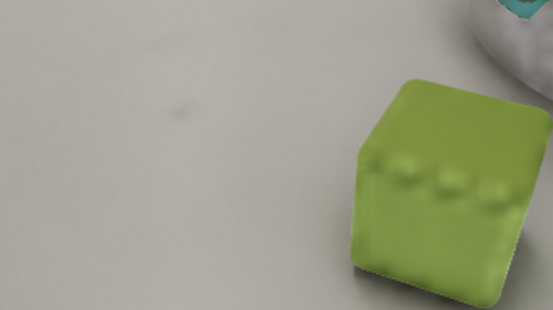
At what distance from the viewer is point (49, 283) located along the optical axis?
0.112 metres

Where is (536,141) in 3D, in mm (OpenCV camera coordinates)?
(40, -2, 98)

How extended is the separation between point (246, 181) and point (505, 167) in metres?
0.057

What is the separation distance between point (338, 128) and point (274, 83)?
25 mm

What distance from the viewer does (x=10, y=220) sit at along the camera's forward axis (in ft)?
0.411

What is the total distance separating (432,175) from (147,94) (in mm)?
87

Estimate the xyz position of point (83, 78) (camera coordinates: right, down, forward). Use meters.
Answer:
(-0.047, -0.019, 0.166)

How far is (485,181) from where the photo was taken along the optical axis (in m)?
0.091

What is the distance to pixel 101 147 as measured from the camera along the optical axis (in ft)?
0.470

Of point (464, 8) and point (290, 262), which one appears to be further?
point (464, 8)

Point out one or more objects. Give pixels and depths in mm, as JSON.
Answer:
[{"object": "green toy block", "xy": [466, 173], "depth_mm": 92}]

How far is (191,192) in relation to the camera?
131mm

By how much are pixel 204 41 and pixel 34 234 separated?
0.079 meters

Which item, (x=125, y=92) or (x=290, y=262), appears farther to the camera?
(x=125, y=92)

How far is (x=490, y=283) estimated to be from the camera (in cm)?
9.9

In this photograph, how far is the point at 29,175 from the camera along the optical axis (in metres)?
0.136

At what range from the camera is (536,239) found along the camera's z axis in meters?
0.118

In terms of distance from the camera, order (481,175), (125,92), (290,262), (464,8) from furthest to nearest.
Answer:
1. (464,8)
2. (125,92)
3. (290,262)
4. (481,175)
